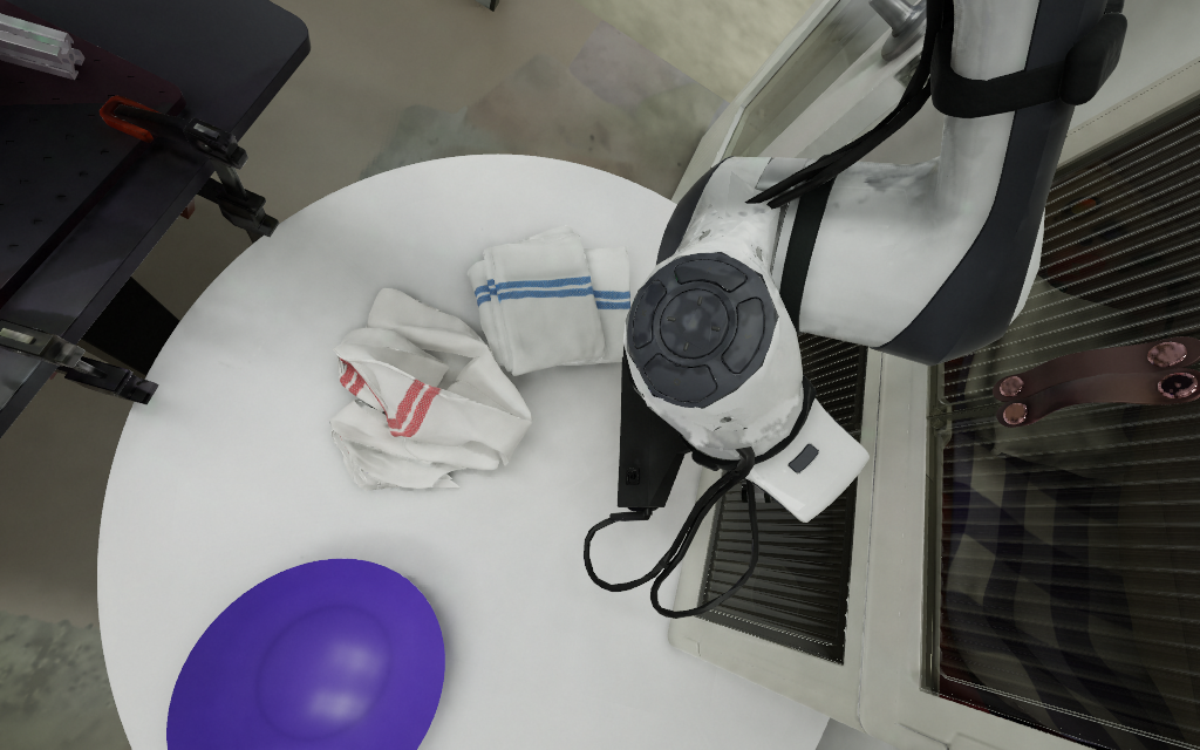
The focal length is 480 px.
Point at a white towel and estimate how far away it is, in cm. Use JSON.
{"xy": [538, 277], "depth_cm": 59.0}
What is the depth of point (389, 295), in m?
0.540
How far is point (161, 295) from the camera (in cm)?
109.5
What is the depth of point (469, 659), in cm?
49.4
